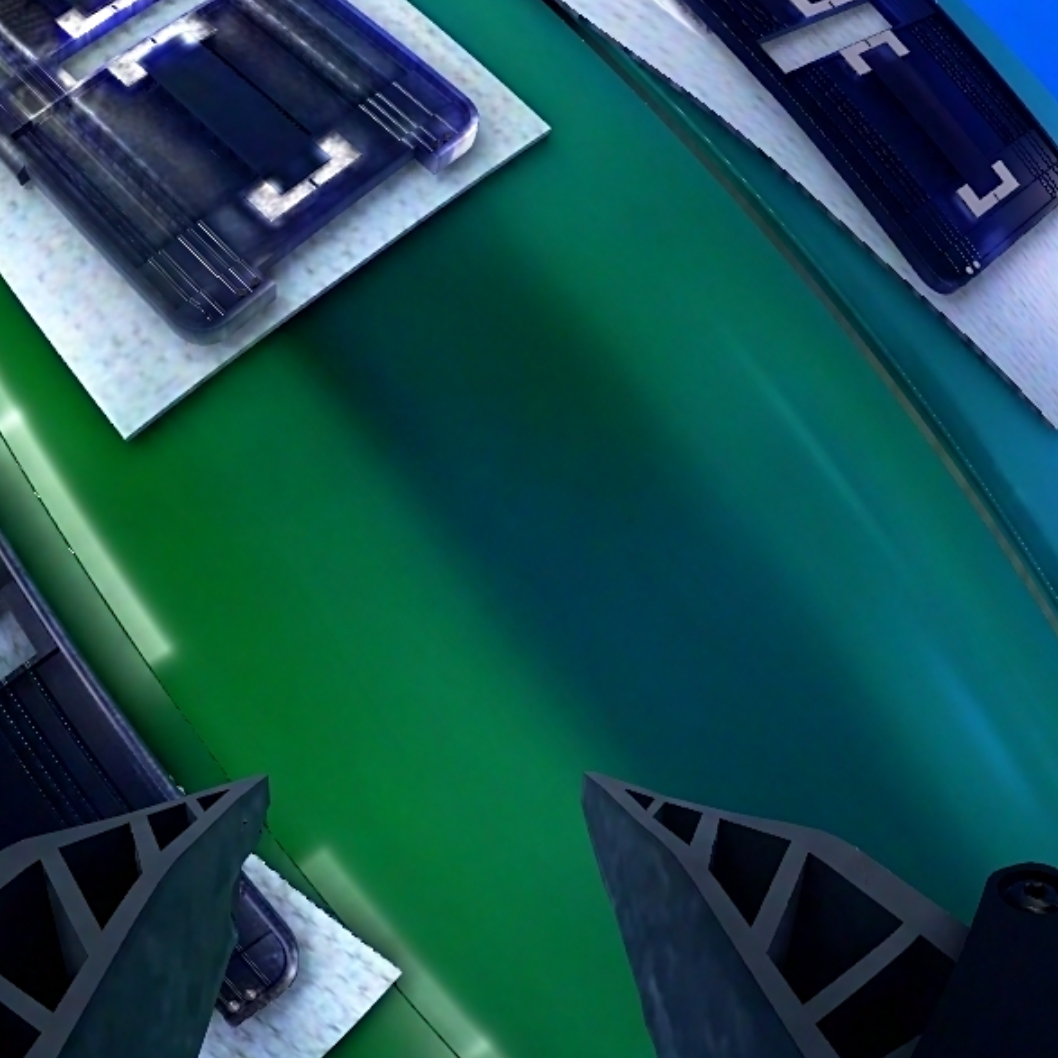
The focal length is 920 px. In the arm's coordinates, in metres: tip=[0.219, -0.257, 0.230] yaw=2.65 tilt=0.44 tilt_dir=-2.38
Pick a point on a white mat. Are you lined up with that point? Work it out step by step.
White mat: at (1053, 337)
Going straight down, the gripper lands at: (345, 754)
Error right in the image ≈ 0.340 m
Error up in the image ≈ 0.175 m
Image right, in the arm's axes = (cos(yaw), sin(yaw)) = (cos(2.65), sin(2.65)) = (-0.882, 0.472)
Image up, in the arm's axes = (-sin(yaw), cos(yaw)) = (-0.472, -0.882)
Move = error right * image right + error up * image up = 0.340 * (-0.882, 0.472) + 0.175 * (-0.472, -0.882) = (-0.382, 0.006) m
Target = tip + move = (0.219, -0.257) + (-0.382, 0.006) = (-0.163, -0.251) m
Length of the move = sqrt((-0.382)^2 + 0.006^2) = 0.382 m
Lined up (within 0.02 m)? 0.382 >= 0.02, so no
